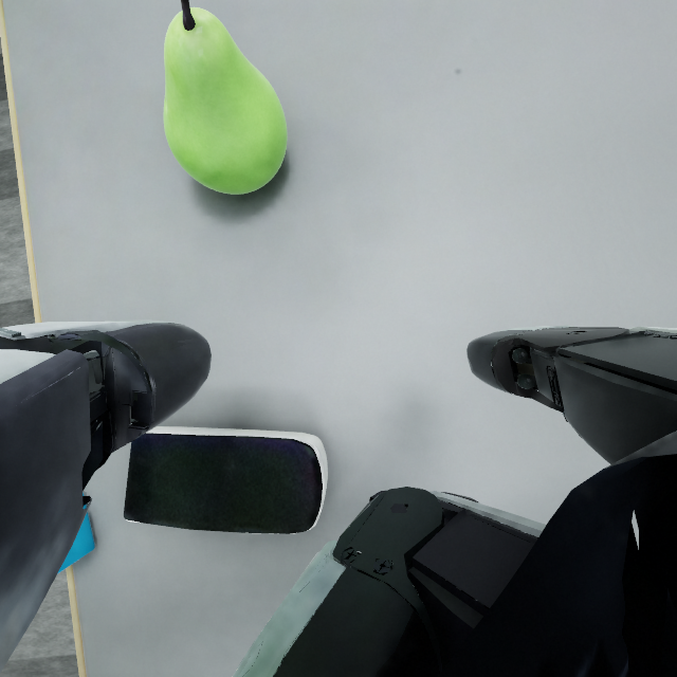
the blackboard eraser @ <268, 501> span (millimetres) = 120
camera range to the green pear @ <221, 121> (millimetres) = 149
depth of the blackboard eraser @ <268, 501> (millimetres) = 161
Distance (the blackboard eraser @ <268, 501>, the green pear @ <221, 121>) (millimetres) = 208
